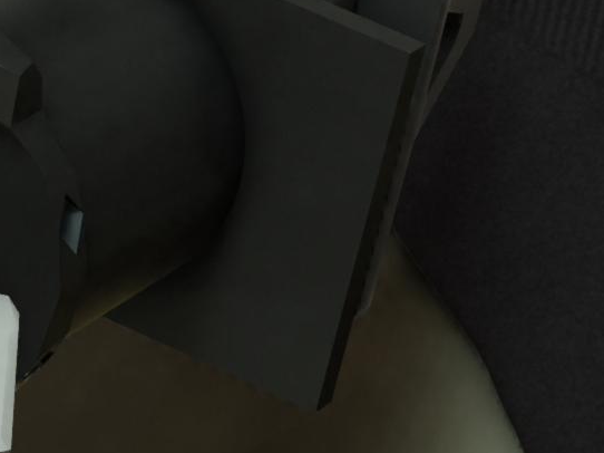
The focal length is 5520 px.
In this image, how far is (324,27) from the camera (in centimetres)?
86.9

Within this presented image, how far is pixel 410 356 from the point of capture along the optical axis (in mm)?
991

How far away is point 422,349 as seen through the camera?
0.99 meters

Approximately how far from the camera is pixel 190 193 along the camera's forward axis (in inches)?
34.15

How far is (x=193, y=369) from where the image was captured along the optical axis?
1.00 m

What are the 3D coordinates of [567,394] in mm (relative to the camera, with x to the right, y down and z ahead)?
(47, 30, 977)

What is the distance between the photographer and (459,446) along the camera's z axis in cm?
98.2

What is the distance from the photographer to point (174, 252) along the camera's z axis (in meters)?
0.87

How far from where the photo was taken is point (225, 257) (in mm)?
890

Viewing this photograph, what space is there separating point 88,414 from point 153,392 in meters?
0.01

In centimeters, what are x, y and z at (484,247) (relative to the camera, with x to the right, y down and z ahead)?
(3.3, 0.4, 99.2)

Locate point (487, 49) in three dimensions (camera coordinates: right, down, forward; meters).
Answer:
(0.034, -0.032, 1.008)

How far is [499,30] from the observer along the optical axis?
100.9 centimetres
